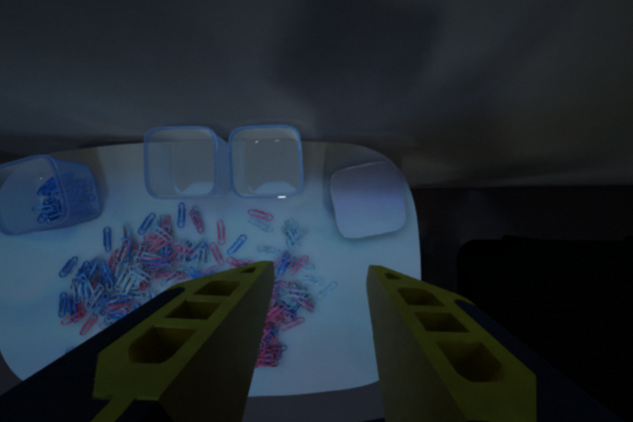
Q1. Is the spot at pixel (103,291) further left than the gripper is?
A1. yes

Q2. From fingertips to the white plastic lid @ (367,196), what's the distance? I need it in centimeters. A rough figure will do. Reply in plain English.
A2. The gap from the gripper tips to the white plastic lid @ (367,196) is around 15 centimeters.

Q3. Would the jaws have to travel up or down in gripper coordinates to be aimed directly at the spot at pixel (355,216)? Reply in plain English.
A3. In gripper coordinates, pointing straight at the spot at pixel (355,216) requires the gripper to move down.

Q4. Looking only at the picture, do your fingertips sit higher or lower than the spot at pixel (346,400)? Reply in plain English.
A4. The fingertips are higher in the picture.

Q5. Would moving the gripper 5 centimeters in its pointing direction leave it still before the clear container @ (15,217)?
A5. yes

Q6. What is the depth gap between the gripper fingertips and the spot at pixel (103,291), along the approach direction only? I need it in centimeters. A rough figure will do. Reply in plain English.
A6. The forward distance from the fingertips along the gripper's pointing direction to the spot at pixel (103,291) is 9 centimeters.

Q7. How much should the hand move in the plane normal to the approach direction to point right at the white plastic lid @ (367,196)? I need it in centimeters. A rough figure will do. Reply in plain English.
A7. The sideways and vertical offset from the gripper's axis to the white plastic lid @ (367,196) is 5 centimeters to the right and 3 centimeters down.

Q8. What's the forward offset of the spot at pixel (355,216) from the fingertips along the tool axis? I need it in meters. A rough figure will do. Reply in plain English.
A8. The forward offset of the spot at pixel (355,216) from the gripper's fingertips along the tool axis is 0.13 meters.

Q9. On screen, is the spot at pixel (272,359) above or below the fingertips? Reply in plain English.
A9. The spot at pixel (272,359) appears below the fingertips in the picture.

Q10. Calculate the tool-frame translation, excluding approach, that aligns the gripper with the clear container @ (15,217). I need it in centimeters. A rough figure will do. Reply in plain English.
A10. Aligning the claw with the clear container @ (15,217) in the gripper's own frame takes 34 centimeters to the left and 4 centimeters down.

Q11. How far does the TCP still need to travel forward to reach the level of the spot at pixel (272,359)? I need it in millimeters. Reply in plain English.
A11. Along the tool axis, the spot at pixel (272,359) sits beyond the tool tip by 57 millimeters.

